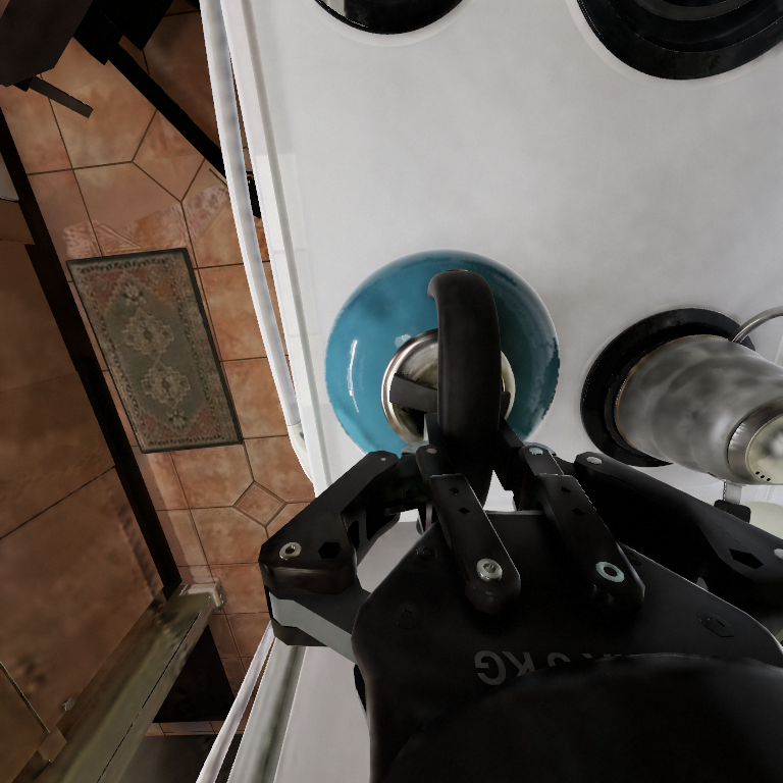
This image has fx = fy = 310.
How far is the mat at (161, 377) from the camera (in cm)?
121.3
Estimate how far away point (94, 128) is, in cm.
103.0
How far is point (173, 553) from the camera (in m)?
1.591
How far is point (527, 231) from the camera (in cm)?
31.2
